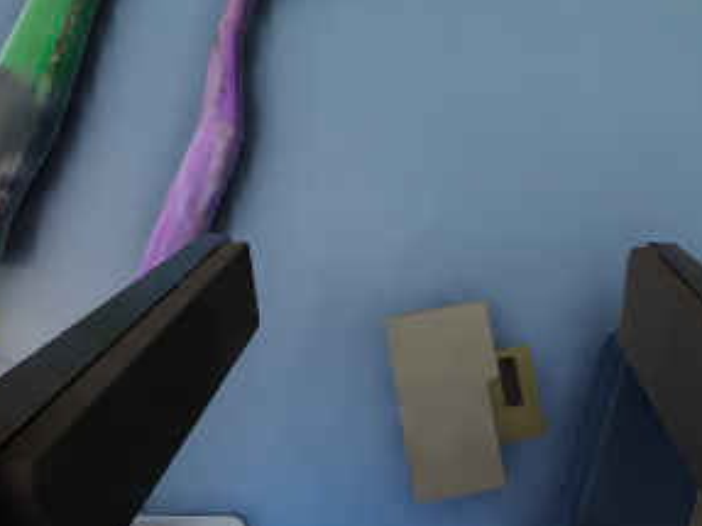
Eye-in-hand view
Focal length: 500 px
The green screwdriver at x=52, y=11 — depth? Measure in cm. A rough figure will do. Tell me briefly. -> The camera sees the green screwdriver at x=52, y=11 at a depth of 13 cm.
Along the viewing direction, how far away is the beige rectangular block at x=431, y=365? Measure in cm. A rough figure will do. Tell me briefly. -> In this image, the depth of the beige rectangular block at x=431, y=365 is roughly 11 cm.
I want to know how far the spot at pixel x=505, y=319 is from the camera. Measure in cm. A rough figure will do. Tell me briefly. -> The spot at pixel x=505, y=319 lies at roughly 12 cm from the camera.
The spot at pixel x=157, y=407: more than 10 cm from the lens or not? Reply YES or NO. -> NO
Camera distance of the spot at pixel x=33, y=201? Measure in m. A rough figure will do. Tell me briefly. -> The spot at pixel x=33, y=201 sits 0.14 m from the camera.
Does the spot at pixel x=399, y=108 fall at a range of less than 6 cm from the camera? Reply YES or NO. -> NO
